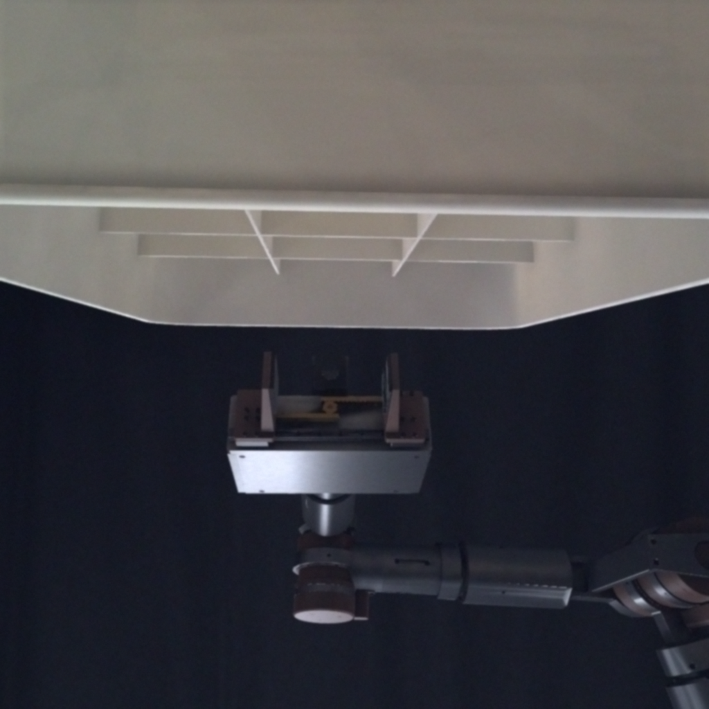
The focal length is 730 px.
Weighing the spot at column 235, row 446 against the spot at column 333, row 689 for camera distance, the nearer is the spot at column 235, row 446.
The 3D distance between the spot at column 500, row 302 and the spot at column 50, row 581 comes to 1.27 meters.
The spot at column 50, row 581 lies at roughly 1.38 meters from the camera.
